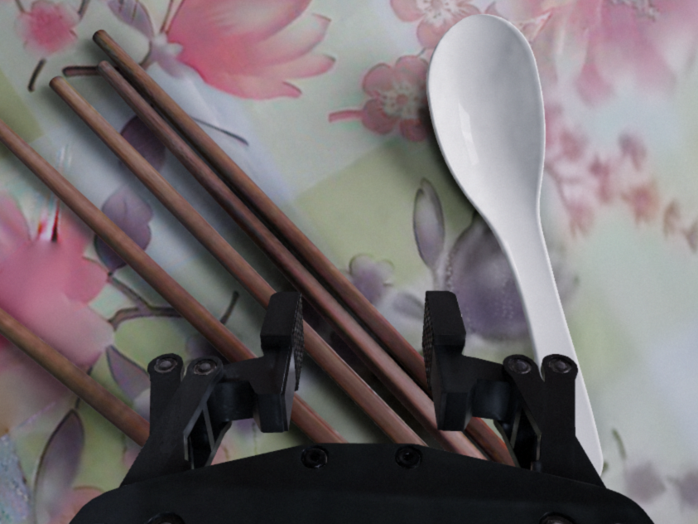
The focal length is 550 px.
Find the distance between the brown chopstick at pixel 262,203 and the spot at pixel 613,500. Reply in plain English.
They're about 0.130 m apart.
Find the distance between the white spoon at pixel 504,132 and the spot at pixel 97,453. Reply in plain English.
They're about 0.174 m apart.
Find the distance between the spot at pixel 493,182 and the spot at pixel 89,493. Reply in plain English.
They're about 0.170 m apart.
Find the distance between the spot at pixel 291,1 and the spot at pixel 69,224. Reply in plain English.
They're about 0.105 m apart.
camera to the spot at pixel 69,224 distance pls
Reply in plain English.
Somewhere near 0.182 m.
How much greater is the camera distance to the white spoon at pixel 504,132 than to the spot at pixel 613,500? Reply in plain English.
The gap is 0.100 m.
